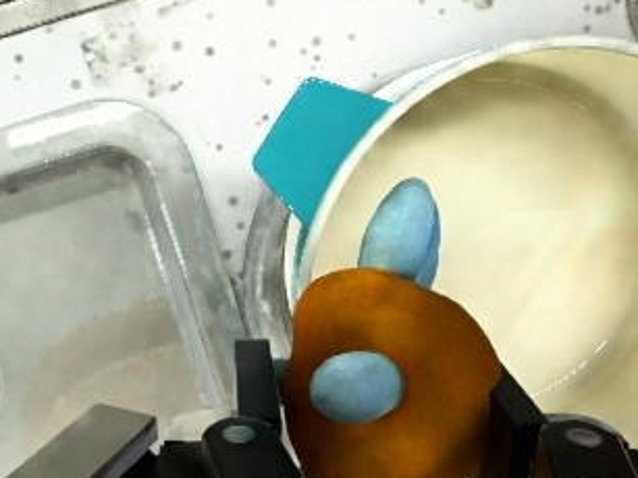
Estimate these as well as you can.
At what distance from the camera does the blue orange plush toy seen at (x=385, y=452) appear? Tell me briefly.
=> Estimated at 5.4 inches.
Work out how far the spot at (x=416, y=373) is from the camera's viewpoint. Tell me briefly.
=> Maybe 5.5 inches.
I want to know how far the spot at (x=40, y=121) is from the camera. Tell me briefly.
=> 10.4 inches or so.
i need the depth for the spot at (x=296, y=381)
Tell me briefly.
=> Maybe 6.0 inches.
